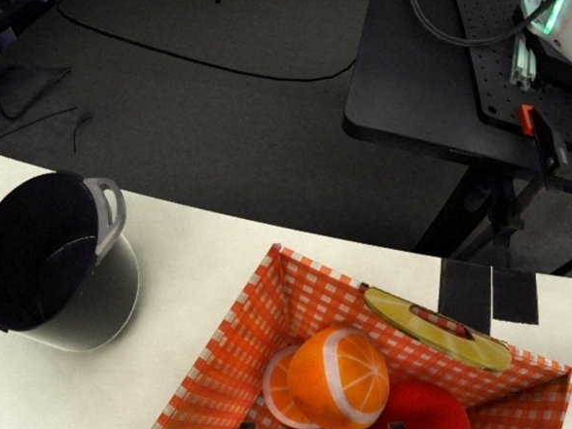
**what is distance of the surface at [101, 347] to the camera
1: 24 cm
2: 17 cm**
1

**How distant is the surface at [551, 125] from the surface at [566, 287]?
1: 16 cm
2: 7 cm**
1

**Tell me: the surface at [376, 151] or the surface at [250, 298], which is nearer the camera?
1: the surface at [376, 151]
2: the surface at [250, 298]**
2

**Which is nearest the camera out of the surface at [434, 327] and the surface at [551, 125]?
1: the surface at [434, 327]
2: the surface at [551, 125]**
1

